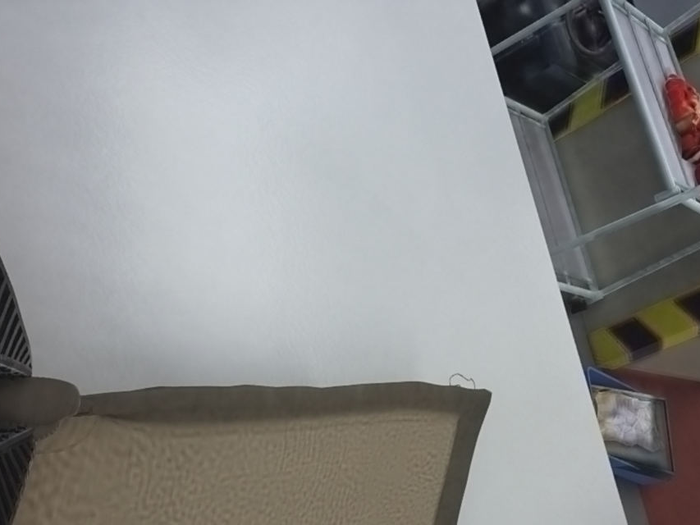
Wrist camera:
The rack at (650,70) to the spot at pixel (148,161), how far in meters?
About 1.787 m

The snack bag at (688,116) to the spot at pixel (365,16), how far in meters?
About 1.558 m

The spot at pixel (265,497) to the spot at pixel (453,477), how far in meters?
About 0.091 m

